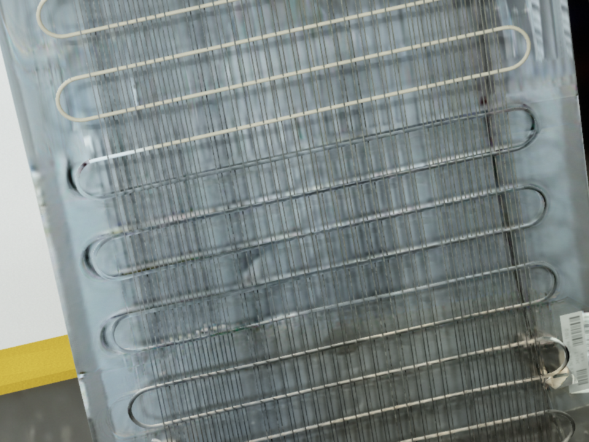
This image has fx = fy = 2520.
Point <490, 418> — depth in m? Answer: Approx. 3.10m
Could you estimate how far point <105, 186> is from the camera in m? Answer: Approx. 2.87m
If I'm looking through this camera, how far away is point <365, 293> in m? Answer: Approx. 2.99m
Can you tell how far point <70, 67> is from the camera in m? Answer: Approx. 2.79m
